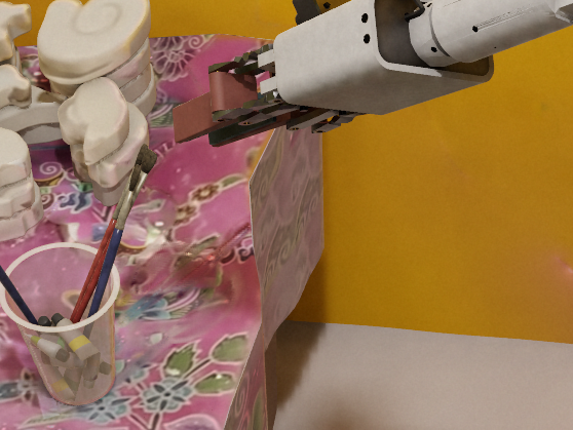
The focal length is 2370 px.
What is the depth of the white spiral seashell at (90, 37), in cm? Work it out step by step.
Actual size ≈ 8.0 cm
Edges: (37, 47), (150, 26)
Size in the image = √((150 − 37)² + (47 − 26)²) = 115 px
Distance from the camera = focal length × actual size / size in the image = 2370 × 8.0 / 115 = 164.9 cm
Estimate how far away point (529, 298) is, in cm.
193.3
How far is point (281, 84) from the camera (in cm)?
126.5
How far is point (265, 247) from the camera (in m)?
1.668
